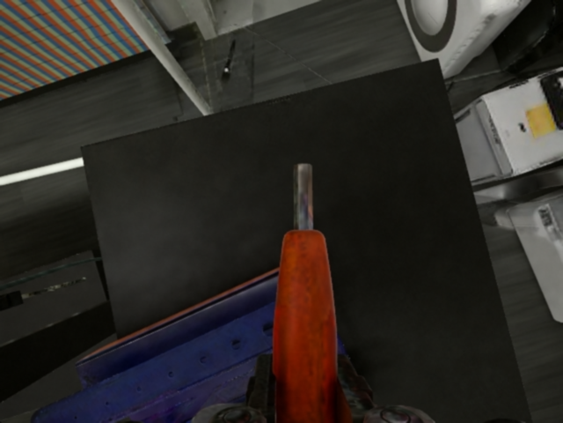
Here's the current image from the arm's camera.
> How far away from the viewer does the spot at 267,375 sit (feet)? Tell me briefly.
About 0.3 ft from the camera.
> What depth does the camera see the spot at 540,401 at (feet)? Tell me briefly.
Looks like 3.8 ft.
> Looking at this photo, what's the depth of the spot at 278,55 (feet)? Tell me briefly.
It's about 4.2 ft away.
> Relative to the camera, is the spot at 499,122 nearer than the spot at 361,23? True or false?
True
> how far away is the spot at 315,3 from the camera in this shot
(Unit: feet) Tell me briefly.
I'd say 4.2 ft.
